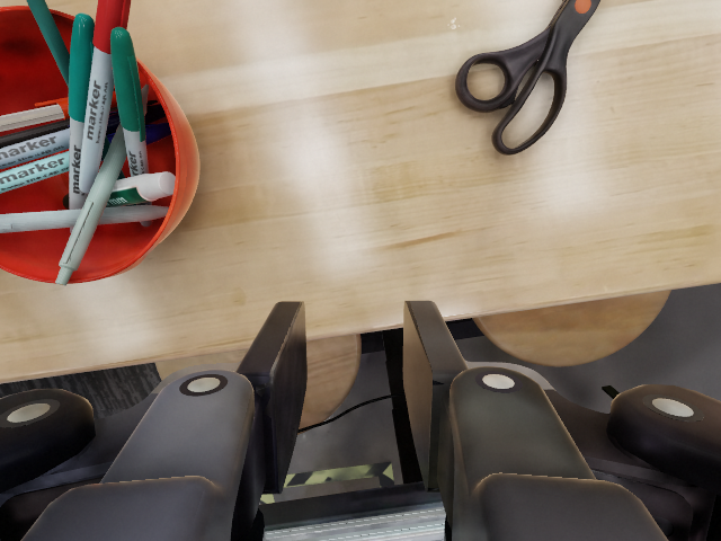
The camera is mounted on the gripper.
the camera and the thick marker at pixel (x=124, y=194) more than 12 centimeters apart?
yes
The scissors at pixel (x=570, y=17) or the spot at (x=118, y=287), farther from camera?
the spot at (x=118, y=287)
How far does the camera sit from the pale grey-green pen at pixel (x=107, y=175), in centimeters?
24.5 centimeters
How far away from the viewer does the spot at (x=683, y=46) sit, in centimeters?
28.8 centimeters
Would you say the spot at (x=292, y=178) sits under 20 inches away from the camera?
yes
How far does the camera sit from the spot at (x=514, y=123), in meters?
0.297 meters
